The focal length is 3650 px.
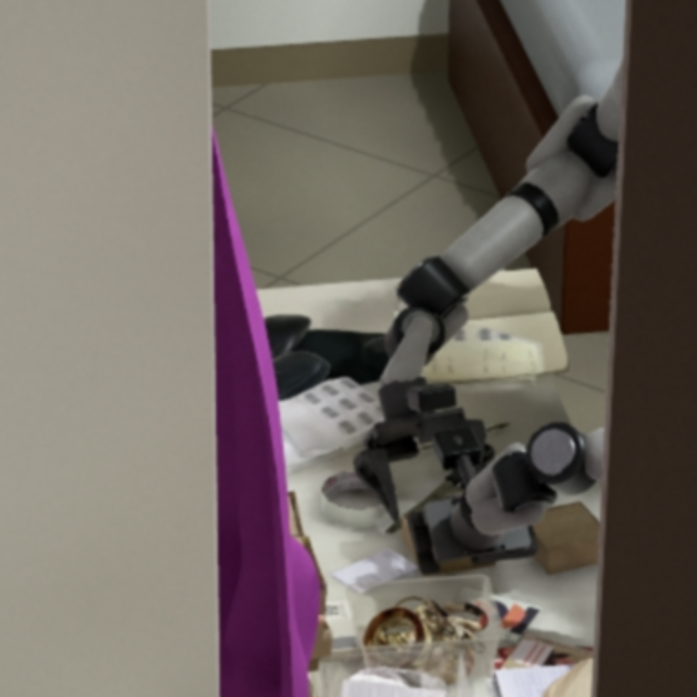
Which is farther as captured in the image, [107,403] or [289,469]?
[289,469]

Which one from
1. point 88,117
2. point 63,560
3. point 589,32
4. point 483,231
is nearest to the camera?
point 88,117

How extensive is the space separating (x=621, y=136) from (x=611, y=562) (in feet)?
0.903

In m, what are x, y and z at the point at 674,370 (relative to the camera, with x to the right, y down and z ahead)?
(0.186, 0.013, 2.089)

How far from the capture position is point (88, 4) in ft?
8.563

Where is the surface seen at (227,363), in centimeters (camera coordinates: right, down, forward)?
(-10.3, 1.2, 311.9)

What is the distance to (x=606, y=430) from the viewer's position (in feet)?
6.933

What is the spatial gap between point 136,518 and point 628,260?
2.846 feet

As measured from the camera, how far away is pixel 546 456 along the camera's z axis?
3.641 meters

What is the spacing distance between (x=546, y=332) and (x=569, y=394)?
54.91 inches

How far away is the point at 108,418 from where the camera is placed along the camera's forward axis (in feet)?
9.131

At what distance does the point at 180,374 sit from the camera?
2.775 meters

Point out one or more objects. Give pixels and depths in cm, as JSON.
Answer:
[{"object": "white paper slips", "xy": [385, 566], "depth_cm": 387.5}]

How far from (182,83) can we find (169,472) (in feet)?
1.090

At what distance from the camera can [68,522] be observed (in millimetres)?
2824

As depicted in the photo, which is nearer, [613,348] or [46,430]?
[613,348]

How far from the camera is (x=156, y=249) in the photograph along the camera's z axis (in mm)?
2718

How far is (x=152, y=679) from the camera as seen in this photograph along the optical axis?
9.549 ft
